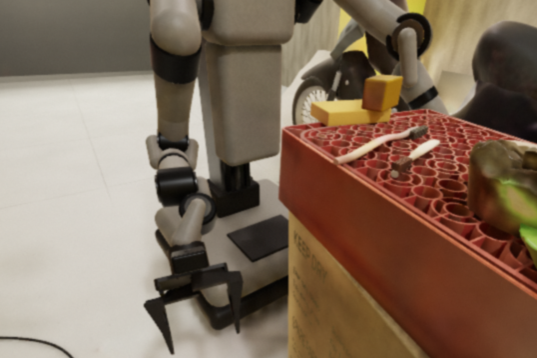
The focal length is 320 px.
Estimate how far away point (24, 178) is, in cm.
161.5
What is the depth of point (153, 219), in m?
1.356
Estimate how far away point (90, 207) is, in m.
1.414
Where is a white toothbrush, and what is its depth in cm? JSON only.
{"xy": [403, 161], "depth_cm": 33.0}
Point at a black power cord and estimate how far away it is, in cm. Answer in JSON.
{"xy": [28, 339], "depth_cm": 85.0}
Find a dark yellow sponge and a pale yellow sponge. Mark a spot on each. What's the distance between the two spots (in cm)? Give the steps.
Dark yellow sponge: pixel (378, 100), depth: about 45.8 cm
Pale yellow sponge: pixel (349, 110), depth: about 46.9 cm
Offset across the image: about 4.1 cm
Depth offset = 46.9 - 45.8 = 1.1 cm
Distance = sqrt(offset across the image^2 + depth offset^2) = sqrt(4.1^2 + 1.1^2) = 4.2 cm
